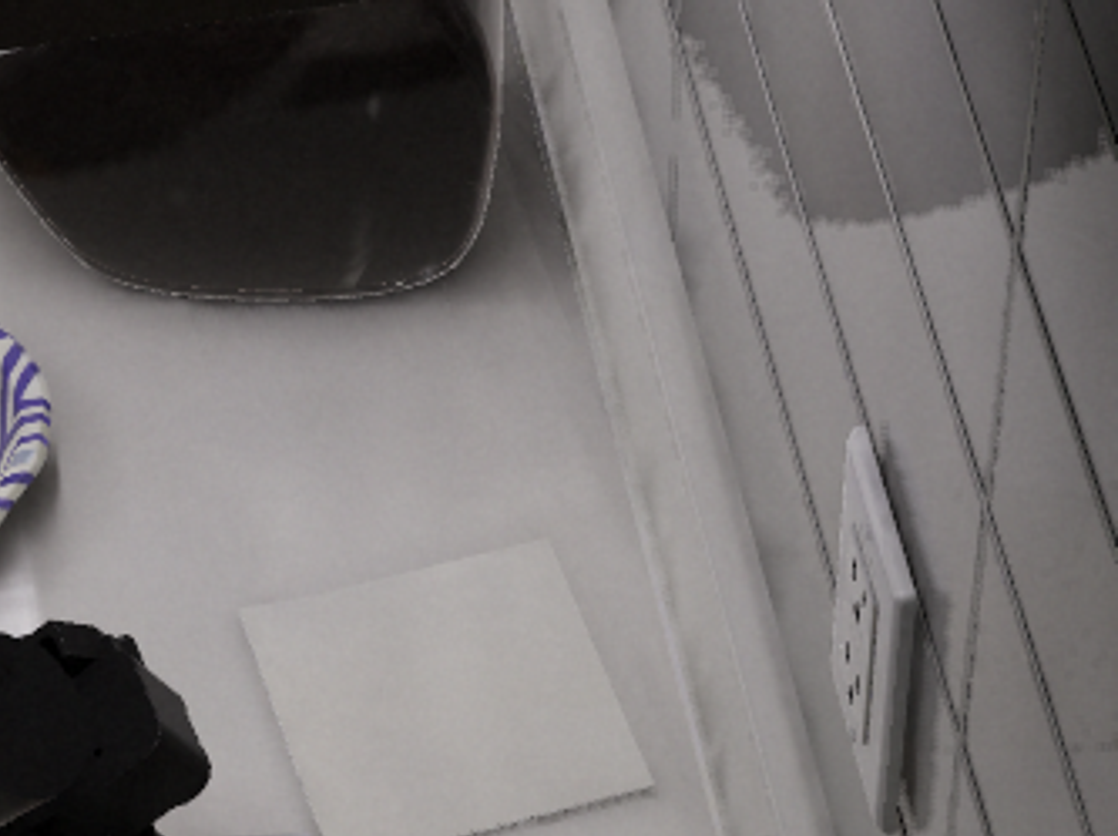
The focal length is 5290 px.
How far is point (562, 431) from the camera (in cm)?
200.7
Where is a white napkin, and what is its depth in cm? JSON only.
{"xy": [394, 659], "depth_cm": 194.0}
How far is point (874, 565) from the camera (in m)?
1.56
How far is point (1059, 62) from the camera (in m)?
1.27
